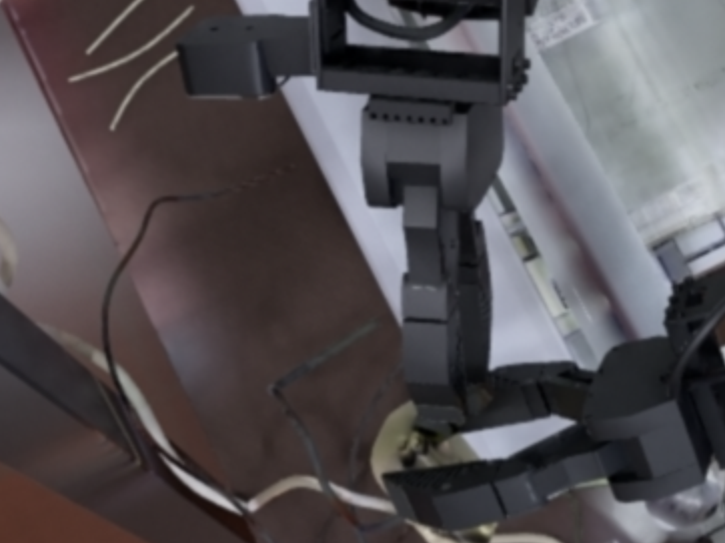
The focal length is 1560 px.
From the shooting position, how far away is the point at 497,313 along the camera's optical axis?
1017mm

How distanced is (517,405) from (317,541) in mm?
261

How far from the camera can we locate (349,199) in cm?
107.1

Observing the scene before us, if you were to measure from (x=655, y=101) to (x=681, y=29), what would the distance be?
0.062 m

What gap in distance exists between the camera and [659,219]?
3.694 feet

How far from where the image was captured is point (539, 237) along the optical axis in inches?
40.21

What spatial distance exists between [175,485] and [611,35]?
1.619 feet

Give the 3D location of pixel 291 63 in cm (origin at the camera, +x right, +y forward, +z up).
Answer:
(-3.4, 78.5, 10.2)

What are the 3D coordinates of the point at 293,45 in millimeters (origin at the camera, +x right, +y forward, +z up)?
(-33, 780, 110)

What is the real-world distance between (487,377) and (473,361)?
1.4 centimetres

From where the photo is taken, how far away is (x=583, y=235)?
1.020 meters

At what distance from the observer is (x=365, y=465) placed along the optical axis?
3.659ft

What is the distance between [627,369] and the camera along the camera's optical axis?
2.744 ft

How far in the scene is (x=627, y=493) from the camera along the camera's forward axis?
81.7 centimetres

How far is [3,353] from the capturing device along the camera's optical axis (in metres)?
0.869

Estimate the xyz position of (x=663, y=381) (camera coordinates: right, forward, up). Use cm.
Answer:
(15.8, 80.7, -5.7)

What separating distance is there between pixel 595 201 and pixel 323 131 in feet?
0.628
